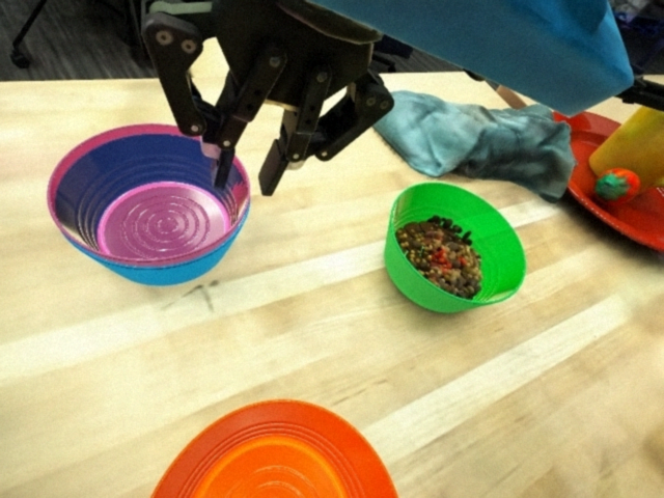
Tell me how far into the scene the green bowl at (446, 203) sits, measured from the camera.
32.7cm

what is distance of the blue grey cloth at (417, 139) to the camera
39.5cm

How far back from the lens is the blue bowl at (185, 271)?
22.2cm

